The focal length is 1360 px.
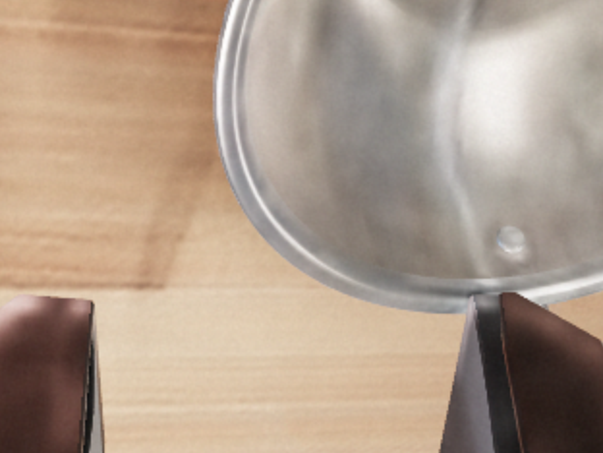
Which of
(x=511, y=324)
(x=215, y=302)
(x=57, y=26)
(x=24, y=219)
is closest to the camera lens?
(x=511, y=324)

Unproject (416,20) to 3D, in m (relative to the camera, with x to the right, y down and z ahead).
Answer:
(0.016, -0.028, 0.185)

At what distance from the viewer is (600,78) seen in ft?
0.64

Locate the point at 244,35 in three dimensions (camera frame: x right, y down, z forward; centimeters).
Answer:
(-0.6, -2.0, 14.1)

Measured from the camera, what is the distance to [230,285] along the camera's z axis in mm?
214

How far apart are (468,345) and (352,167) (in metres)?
0.07

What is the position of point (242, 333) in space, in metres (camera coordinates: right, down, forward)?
(-0.010, 0.018, 0.224)

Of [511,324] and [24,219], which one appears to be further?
[24,219]

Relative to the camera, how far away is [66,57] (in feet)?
0.57

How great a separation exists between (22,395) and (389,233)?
0.288 feet

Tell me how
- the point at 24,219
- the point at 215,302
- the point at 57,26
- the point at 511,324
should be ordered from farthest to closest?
1. the point at 215,302
2. the point at 24,219
3. the point at 57,26
4. the point at 511,324

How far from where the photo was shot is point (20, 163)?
0.18 m

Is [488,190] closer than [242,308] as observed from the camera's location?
Yes

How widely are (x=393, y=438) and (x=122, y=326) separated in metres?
0.07

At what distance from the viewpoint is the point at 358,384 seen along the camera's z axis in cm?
24.4

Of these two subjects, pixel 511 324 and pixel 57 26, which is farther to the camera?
pixel 57 26

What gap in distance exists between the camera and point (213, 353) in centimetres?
22.5

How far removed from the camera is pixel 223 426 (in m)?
0.24

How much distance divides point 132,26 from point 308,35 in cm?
2.3

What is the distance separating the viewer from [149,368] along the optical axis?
223mm

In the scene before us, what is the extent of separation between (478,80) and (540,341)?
0.09 metres

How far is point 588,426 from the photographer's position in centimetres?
10.1

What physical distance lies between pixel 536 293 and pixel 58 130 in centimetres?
6.9
